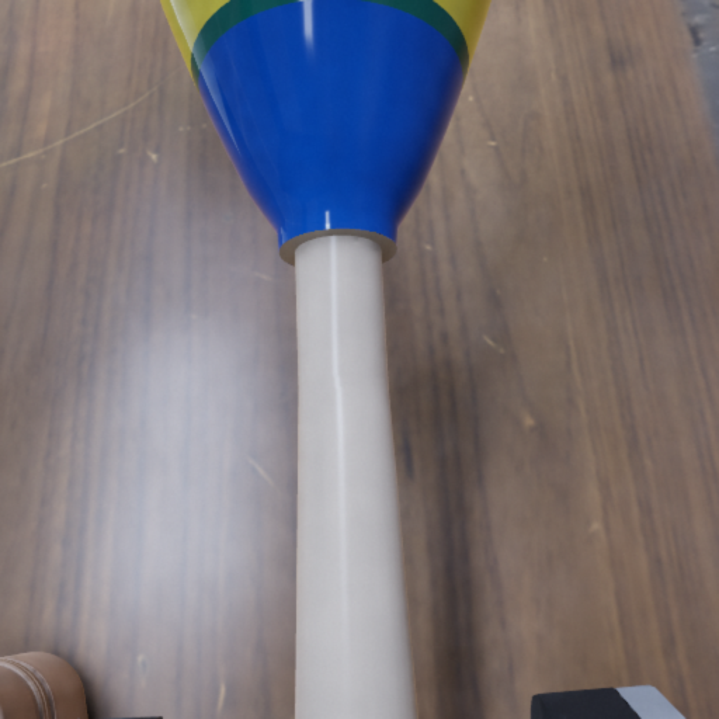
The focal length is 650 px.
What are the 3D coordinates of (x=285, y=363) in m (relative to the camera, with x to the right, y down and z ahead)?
(-0.025, 0.001, 0.219)

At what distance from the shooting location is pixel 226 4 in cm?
8.3

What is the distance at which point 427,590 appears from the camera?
0.640 feet

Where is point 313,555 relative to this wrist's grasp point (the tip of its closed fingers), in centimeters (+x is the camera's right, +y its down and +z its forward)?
(-0.5, -2.6, -0.3)

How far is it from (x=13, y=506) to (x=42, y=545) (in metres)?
0.016

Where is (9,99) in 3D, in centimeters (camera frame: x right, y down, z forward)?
(-13.6, -10.1, 25.3)

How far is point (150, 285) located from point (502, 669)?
167mm

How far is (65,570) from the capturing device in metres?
0.195

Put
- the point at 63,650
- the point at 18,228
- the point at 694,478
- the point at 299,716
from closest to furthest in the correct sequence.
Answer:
the point at 299,716
the point at 63,650
the point at 694,478
the point at 18,228

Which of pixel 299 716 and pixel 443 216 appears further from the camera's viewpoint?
pixel 443 216

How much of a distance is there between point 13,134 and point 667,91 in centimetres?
25.7

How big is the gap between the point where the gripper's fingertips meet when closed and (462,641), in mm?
117

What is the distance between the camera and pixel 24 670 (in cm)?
15.9

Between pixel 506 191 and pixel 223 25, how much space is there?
0.176 metres

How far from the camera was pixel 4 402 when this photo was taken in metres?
0.212

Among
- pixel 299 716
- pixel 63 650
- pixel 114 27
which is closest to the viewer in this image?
pixel 299 716

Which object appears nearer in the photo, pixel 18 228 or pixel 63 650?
pixel 63 650

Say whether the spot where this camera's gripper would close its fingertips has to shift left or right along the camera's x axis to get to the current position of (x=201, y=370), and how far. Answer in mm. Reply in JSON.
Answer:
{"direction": "left", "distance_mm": 52}

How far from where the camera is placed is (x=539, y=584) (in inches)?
7.73

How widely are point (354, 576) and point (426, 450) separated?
134mm

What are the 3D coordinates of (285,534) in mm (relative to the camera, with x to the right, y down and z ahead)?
(-23, 54, 200)

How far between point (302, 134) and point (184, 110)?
19.3 cm

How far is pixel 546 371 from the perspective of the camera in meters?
0.220

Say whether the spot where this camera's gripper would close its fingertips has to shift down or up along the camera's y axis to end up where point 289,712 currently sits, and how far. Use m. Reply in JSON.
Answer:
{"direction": "down", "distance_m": 0.050}

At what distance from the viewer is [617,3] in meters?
0.277

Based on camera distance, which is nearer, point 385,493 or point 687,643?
point 385,493

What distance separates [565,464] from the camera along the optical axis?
20.9 cm
